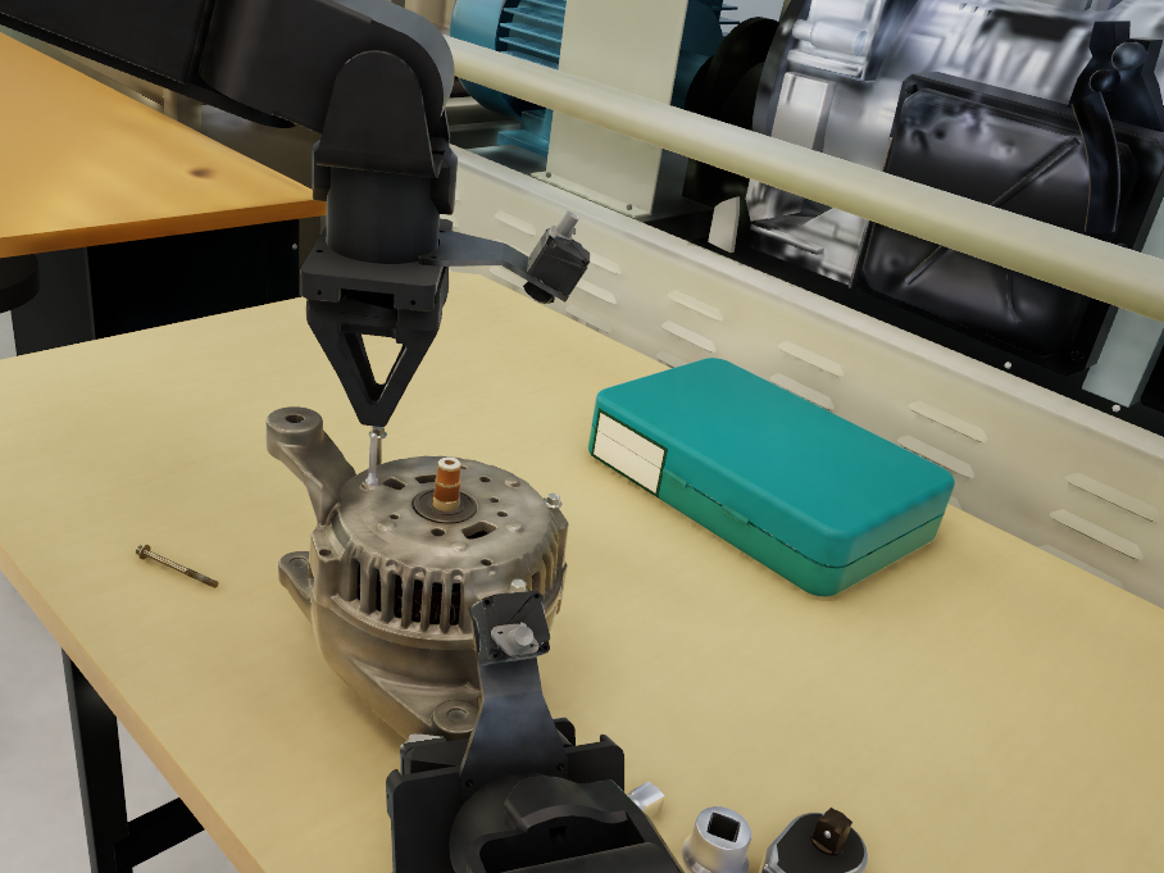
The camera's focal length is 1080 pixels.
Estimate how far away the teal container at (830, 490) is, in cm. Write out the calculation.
Physical size: about 26.9 cm
Edges: (598, 392), (915, 550)
Size in pixels = sqrt((915 - 598)^2 + (550 - 392)^2) = 354 px
Depth = focal length * physical size / size in pixels = 1080 * 26.9 / 354 = 82.1 cm
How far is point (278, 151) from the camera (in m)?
1.913
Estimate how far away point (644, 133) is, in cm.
103.6
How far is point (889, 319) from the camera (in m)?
1.198
